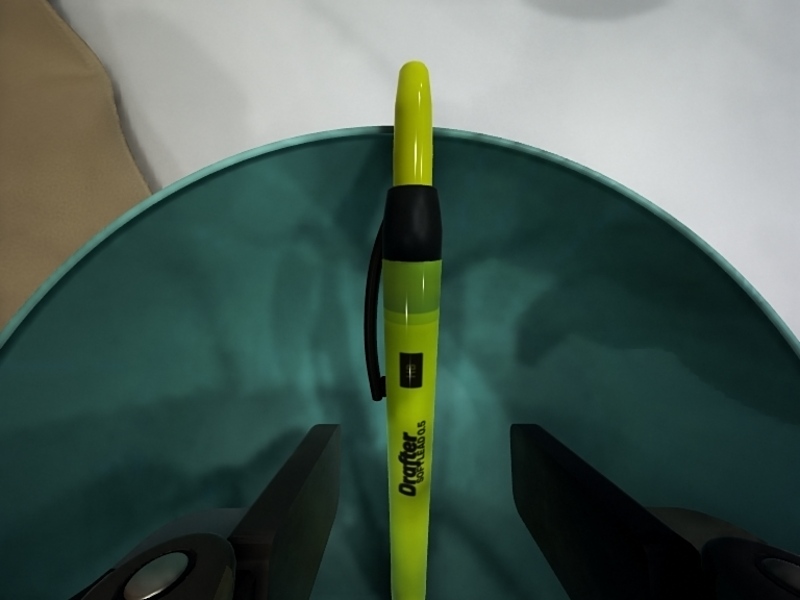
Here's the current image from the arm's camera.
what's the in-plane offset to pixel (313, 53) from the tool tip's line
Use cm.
Left by 5.2 centimetres, up by 17.3 centimetres.
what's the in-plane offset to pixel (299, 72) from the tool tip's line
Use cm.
Left by 5.8 centimetres, up by 16.3 centimetres.
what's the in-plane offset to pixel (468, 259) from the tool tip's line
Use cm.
Right by 1.8 centimetres, up by 5.9 centimetres.
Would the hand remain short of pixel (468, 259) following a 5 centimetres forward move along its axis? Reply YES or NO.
NO.
